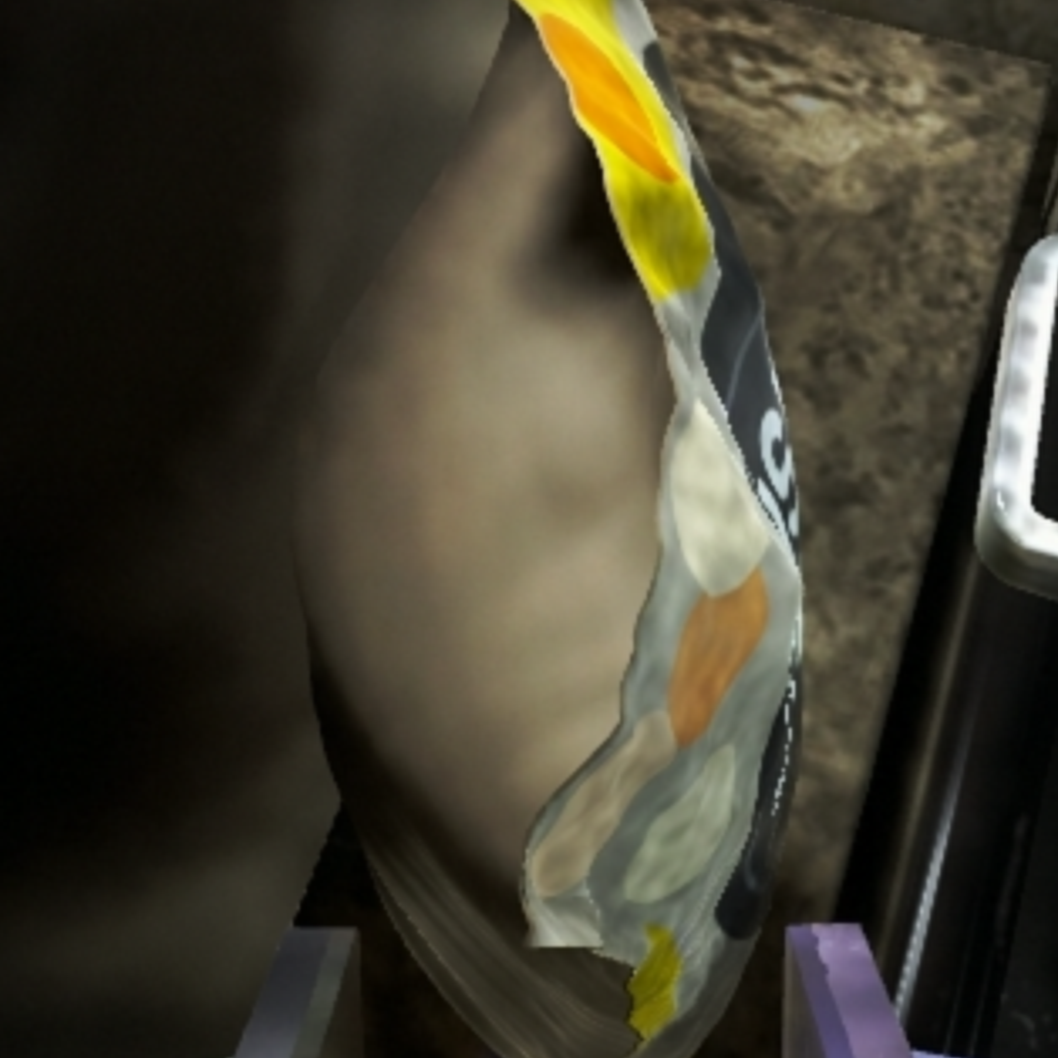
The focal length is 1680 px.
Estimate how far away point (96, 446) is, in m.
0.246
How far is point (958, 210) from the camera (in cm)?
56.9
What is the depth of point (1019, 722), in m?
0.408
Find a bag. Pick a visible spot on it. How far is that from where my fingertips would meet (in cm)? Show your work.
Where the fingertips would meet: pixel (572, 1005), depth ≈ 17.4 cm
Bag: pixel (598, 891), depth ≈ 20.1 cm
Ahead = object depth - fingertip depth = 20.1 - 17.4 = 2.7 cm
Right of the fingertips ≈ 0.3 cm
Down from the fingertips ≈ -0.8 cm
Total distance = sqrt(ahead^2 + right^2 + down^2) = sqrt(2.7^2 + 0.3^2 + (-0.8)^2) = 2.8 cm
